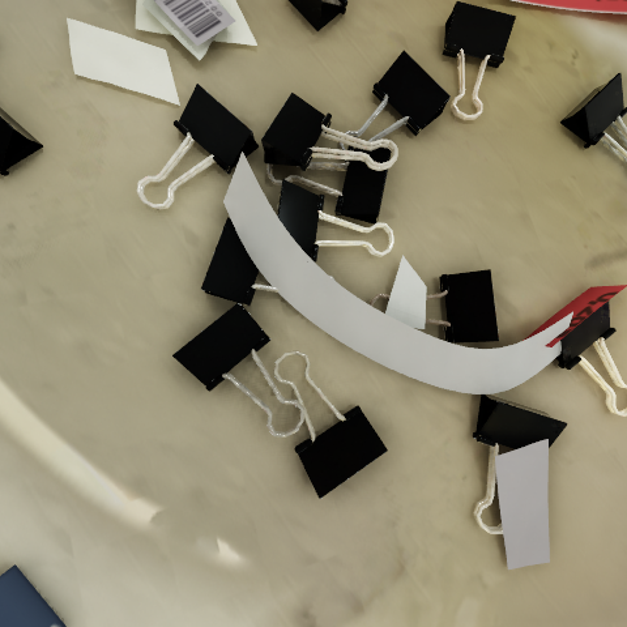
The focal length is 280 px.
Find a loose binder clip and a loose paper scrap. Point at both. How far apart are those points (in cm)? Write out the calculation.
Loose binder clip: pixel (425, 103), depth ~ 10.9 cm
Loose paper scrap: pixel (363, 321), depth ~ 9.4 cm
Offset across the image ~ 8.7 cm
Depth offset = 10.9 - 9.4 = 1.5 cm
Straight-line distance = sqrt(offset across the image**2 + depth offset**2) = sqrt(8.7**2 + 1.5**2) = 8.8 cm
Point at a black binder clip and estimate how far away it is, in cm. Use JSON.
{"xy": [584, 325], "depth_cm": 10.2}
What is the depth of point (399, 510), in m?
0.096
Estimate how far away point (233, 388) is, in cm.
9.6
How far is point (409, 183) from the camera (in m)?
0.112
